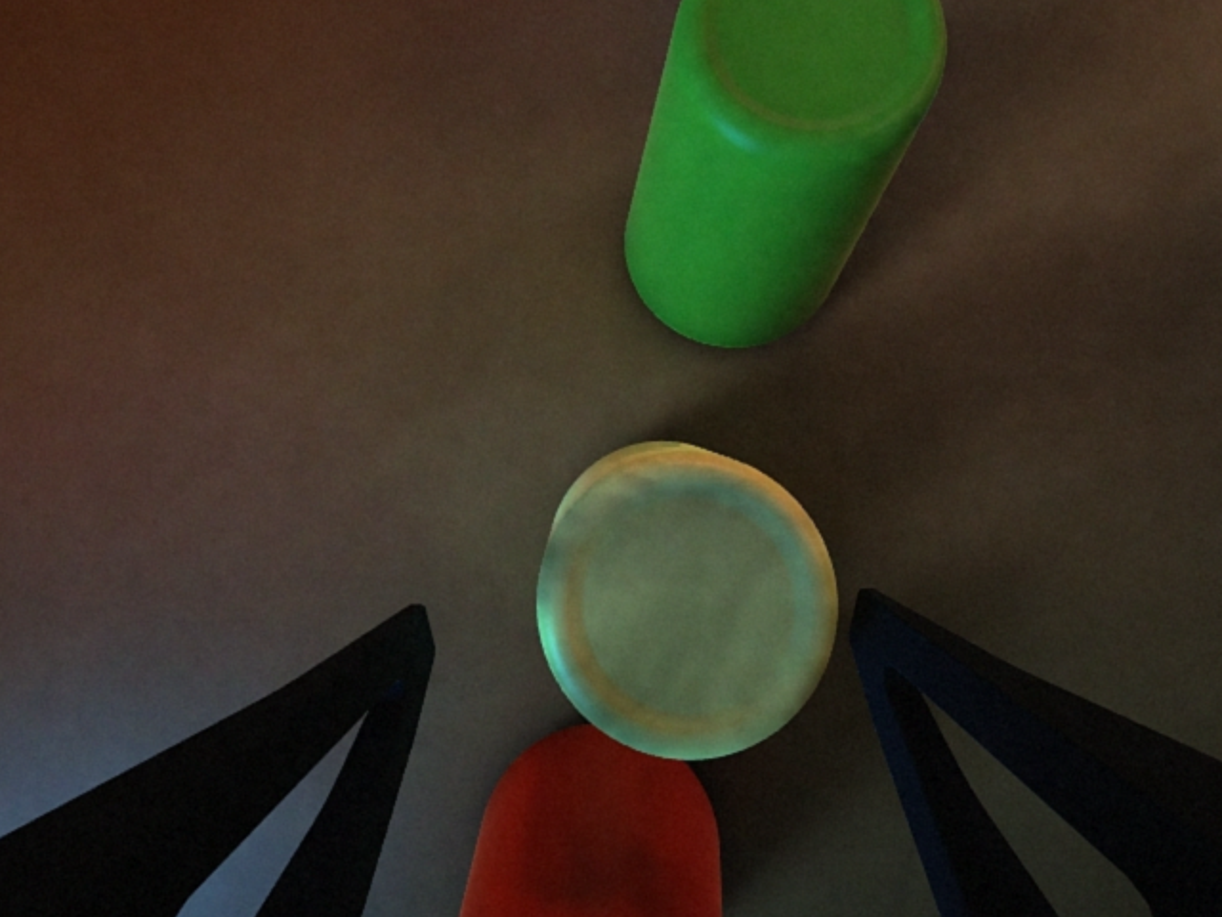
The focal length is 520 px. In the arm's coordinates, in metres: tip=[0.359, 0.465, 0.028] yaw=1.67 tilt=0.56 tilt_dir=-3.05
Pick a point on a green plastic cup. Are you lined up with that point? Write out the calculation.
Green plastic cup: at (776, 134)
Spot straight below the gripper: (637, 573)
Gap right in the picture ≈ 0.028 m
Gap up in the picture ≈ 0.095 m
Picture right, in the arm's axes = (cos(yaw), sin(yaw)) = (cos(1.67), sin(1.67)) = (-0.099, 0.995)
Picture up, in the arm's axes = (-sin(yaw), cos(yaw)) = (-0.995, -0.099)
Move = gap right · picture right + gap up · picture up = 0.028 · (-0.099, 0.995) + 0.095 · (-0.995, -0.099) = (-0.097, 0.018) m
New position = tip + move = (0.359, 0.465) + (-0.097, 0.018) = (0.262, 0.483) m
Length of the move = √((-0.097)² + 0.018²) = 0.099 m
Lined up (within 0.02 m)? 0.099 ≥ 0.02, so no
